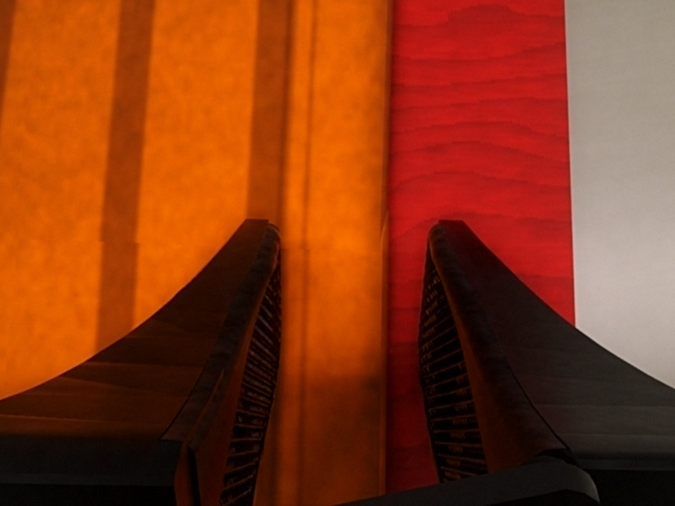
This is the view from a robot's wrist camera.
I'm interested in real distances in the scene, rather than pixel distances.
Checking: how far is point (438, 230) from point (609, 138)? Around 15.3 cm
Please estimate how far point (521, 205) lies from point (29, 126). Around 9.2 cm
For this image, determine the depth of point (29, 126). Around 14.6 cm
